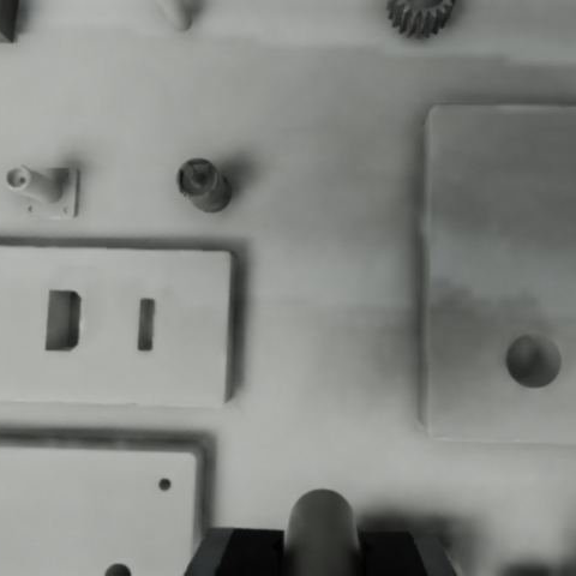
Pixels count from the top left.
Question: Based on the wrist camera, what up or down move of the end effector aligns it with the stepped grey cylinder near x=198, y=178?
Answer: 9.2cm up.

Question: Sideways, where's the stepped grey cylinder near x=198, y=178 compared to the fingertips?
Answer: 3.8cm to the left.

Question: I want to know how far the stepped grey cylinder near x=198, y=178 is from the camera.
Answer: 11.9cm.

